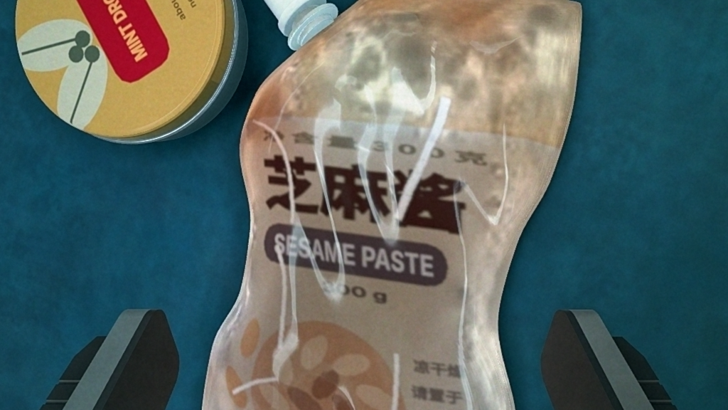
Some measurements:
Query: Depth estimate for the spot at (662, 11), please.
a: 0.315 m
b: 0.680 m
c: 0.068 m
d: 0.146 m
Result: d
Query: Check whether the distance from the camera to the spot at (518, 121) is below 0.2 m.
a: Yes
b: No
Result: a
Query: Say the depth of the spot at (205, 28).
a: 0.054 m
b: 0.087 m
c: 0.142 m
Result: c
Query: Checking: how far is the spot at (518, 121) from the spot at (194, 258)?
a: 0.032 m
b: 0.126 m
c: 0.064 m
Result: b
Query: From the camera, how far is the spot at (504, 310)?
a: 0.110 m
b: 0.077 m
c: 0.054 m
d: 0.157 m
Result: d
